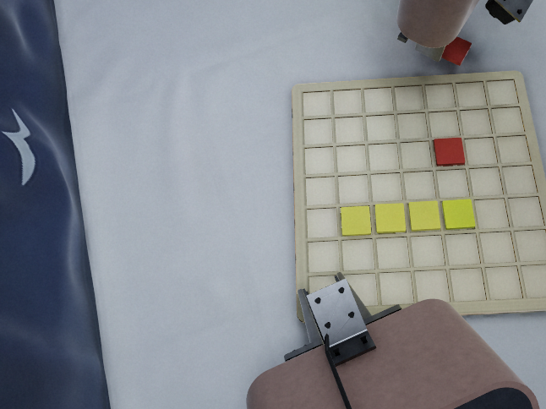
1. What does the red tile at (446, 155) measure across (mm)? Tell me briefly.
I'd say 27 millimetres.
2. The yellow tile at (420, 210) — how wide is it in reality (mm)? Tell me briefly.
Around 26 millimetres, I'd say.
